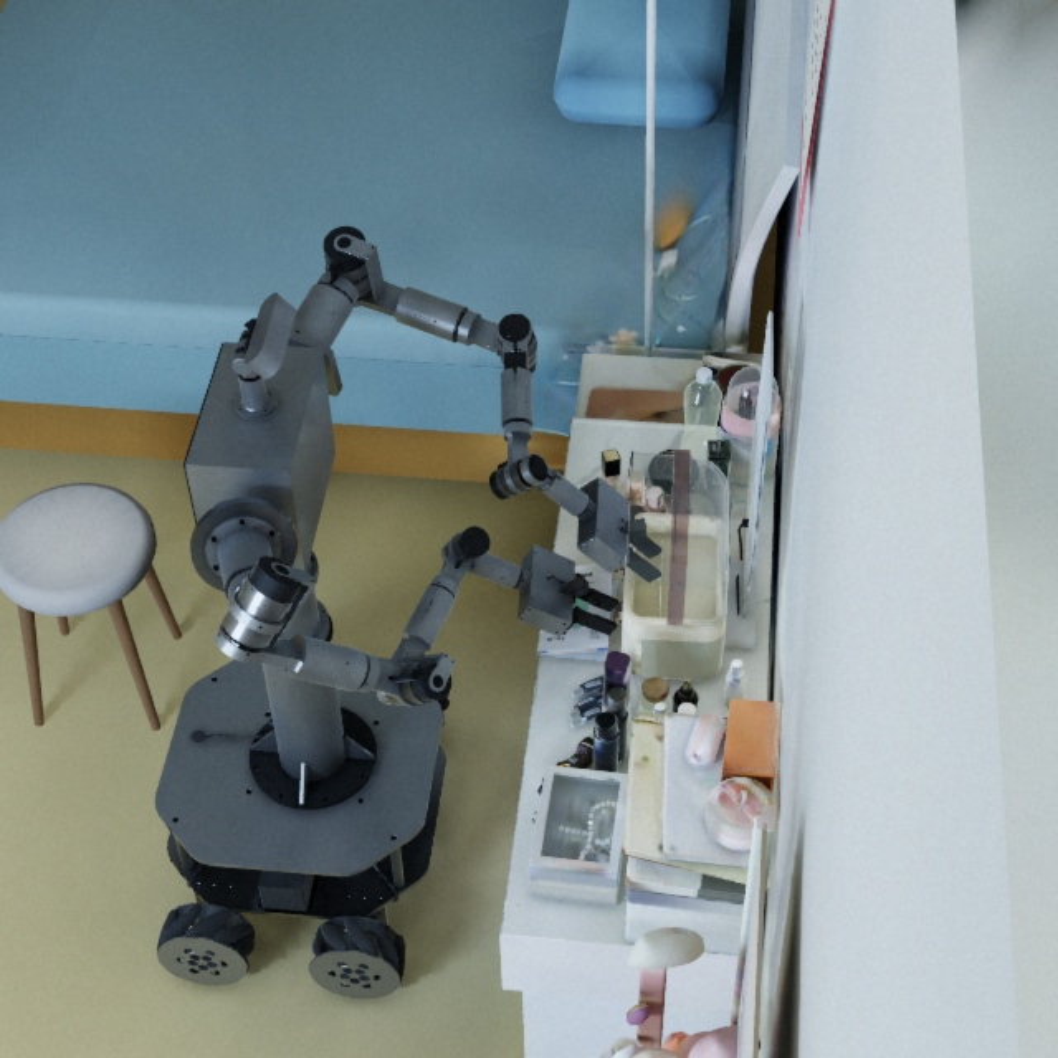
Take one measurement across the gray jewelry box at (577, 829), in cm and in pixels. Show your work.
Actual span ~ 19.6 cm
Opposite edges: (571, 884), (584, 768)
Span in pixels = sqrt((584 - 571)**2 + (884 - 768)**2) = 117 px
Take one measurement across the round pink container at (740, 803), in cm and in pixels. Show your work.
Actual span ~ 7.6 cm
Opposite edges: (717, 803), (768, 803)
Span in pixels = 768 - 717 = 51 px
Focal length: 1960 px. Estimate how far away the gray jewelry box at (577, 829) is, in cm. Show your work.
Distance = focal length * actual span / span in pixels = 1960 * 19.6 / 117 = 328.3 cm
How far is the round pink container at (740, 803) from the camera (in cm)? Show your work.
Distance = focal length * actual span / span in pixels = 1960 * 7.6 / 51 = 292.1 cm
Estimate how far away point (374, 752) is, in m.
3.842
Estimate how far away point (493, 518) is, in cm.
471.0
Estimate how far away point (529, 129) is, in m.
4.839
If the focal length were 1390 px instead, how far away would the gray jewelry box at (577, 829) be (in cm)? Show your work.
Distance = focal length * actual span / span in pixels = 1390 * 19.6 / 117 = 232.9 cm
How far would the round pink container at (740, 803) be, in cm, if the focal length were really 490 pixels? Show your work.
Distance = focal length * actual span / span in pixels = 490 * 7.6 / 51 = 73.0 cm
